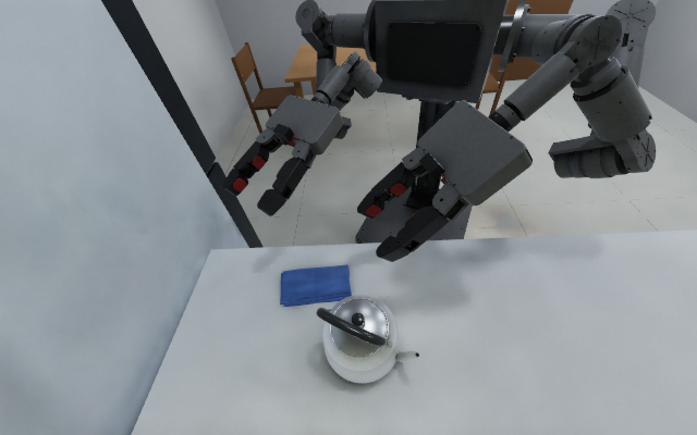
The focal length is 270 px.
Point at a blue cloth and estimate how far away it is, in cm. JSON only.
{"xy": [294, 290], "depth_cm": 67.2}
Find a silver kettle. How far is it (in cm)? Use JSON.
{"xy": [364, 363], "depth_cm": 48.4}
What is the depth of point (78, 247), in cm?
46.1
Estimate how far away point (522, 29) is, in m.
0.649
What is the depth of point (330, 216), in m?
2.075
